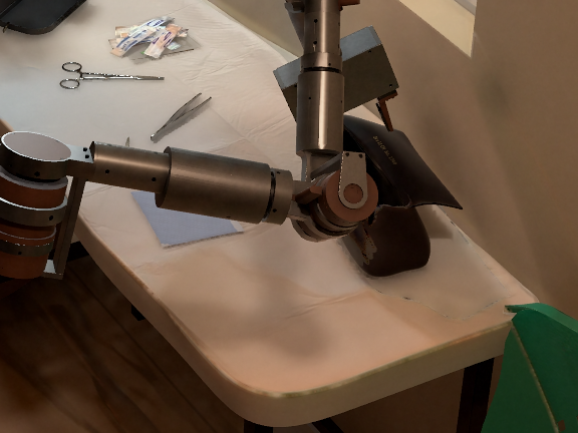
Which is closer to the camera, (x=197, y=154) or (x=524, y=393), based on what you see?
(x=197, y=154)

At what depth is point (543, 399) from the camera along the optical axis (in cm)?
296.5

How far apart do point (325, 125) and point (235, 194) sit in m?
0.18

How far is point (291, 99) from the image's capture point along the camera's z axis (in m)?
2.82

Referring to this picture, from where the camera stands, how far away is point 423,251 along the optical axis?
9.905ft

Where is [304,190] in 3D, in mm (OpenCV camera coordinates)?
(18, -30, 2542)

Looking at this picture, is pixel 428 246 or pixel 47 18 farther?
pixel 47 18

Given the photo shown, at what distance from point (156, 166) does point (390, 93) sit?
18.58 inches

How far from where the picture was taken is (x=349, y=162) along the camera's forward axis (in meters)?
2.53

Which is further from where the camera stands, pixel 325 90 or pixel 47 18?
pixel 47 18

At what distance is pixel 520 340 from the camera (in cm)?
296.6

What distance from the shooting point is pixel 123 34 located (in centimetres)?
351.1

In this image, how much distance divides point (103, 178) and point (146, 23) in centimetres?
107.0

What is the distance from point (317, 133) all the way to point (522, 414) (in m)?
0.59

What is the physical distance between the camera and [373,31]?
2.83 meters

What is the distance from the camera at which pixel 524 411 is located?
2.99 metres

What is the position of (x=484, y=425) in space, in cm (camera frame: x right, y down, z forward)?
(27.4, 29.4, 304.5)
